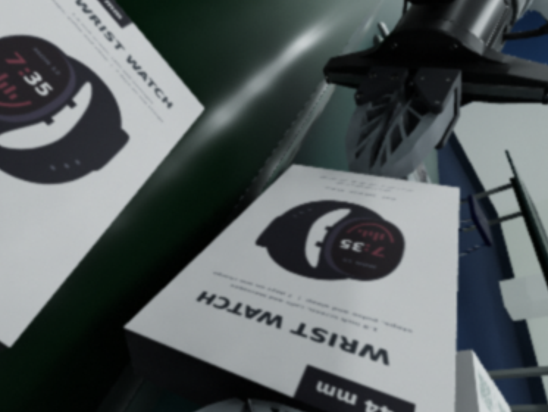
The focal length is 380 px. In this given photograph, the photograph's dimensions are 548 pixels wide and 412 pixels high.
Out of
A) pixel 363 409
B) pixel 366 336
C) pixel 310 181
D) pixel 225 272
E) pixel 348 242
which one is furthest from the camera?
pixel 310 181

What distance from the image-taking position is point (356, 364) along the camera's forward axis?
0.11 metres

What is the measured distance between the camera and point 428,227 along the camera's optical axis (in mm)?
184

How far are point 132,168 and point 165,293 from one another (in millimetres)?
62

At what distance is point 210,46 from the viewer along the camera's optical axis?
12.01 inches

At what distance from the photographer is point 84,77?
0.17 m

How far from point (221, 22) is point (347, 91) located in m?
0.26

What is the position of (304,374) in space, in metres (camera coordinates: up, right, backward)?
(-0.048, 0.009, -0.110)

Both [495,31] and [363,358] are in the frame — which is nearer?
[363,358]

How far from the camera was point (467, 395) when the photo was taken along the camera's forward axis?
7.11 inches

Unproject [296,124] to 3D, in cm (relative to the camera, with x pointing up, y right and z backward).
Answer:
(7.9, 2.1, -37.5)

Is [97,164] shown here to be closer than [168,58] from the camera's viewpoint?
Yes

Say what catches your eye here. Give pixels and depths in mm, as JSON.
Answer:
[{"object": "white watch box", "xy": [241, 315], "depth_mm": 130}]

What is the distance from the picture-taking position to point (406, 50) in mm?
269

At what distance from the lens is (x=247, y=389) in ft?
0.36

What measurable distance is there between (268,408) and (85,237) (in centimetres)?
9.0

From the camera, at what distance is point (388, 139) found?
244mm

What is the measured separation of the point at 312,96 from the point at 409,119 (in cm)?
19.6
